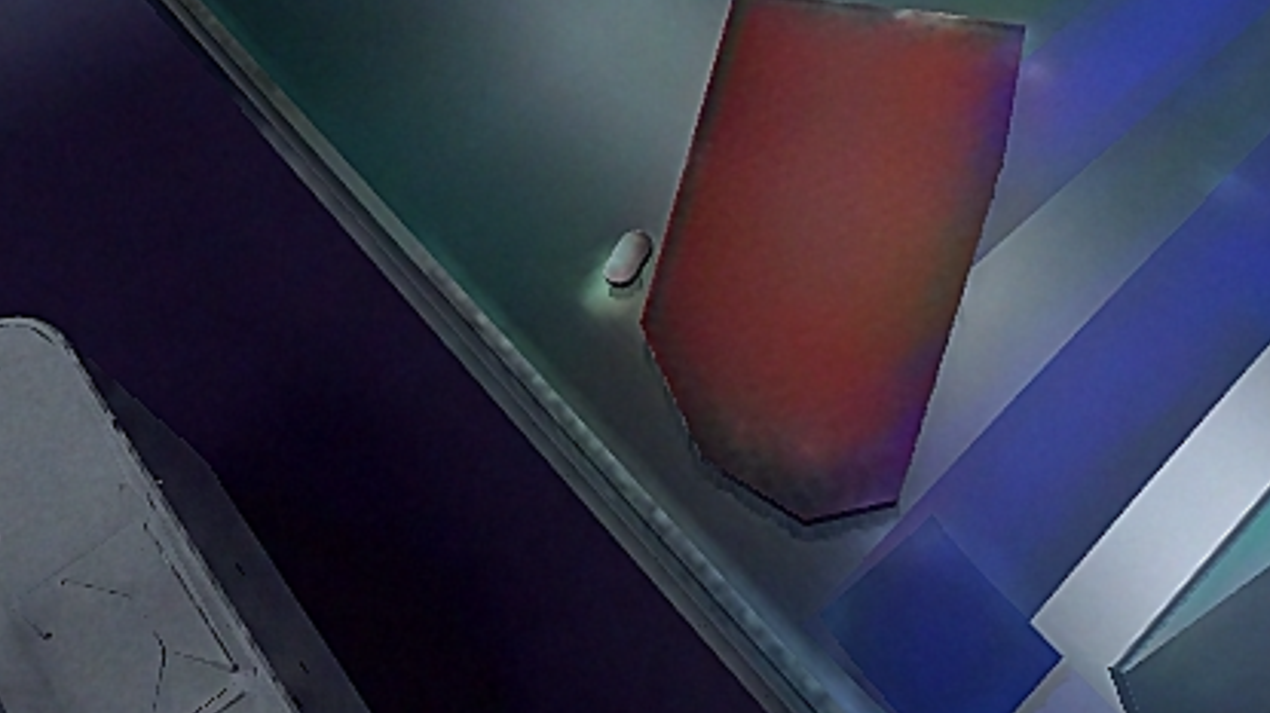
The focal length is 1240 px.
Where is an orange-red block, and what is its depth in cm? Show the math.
Pixel: (827, 136)
Edge pixels: (673, 206), (963, 289)
Apparent size = √((963 − 673)² + (289 − 206)²) = 302 px
Actual size ≈ 3.7 cm
Distance from the camera = focal length × actual size / apparent size = 1240 × 3.7 / 302 = 15.2 cm
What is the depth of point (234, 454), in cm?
100.0
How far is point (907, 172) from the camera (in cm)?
15.3
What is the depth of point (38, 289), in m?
1.09
